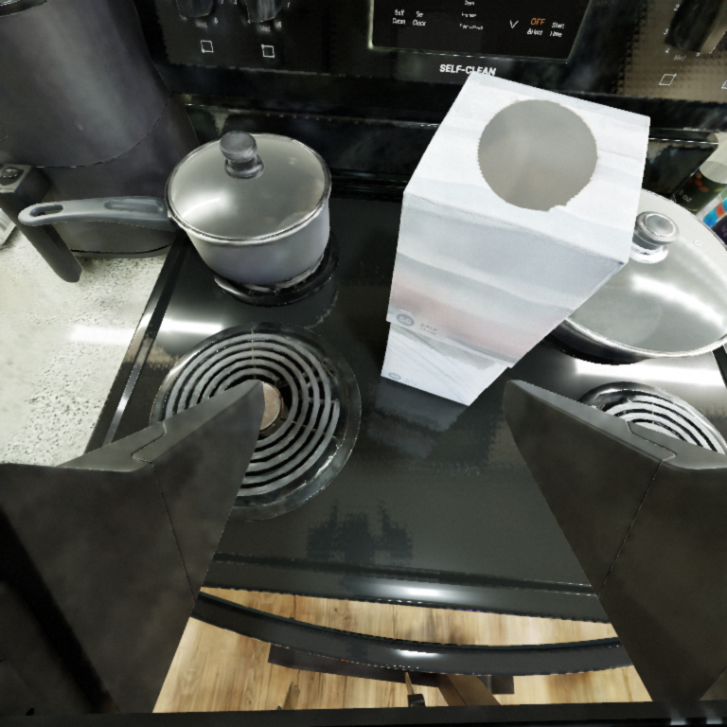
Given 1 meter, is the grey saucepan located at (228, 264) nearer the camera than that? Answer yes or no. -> yes
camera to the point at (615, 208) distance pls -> about 0.170 meters
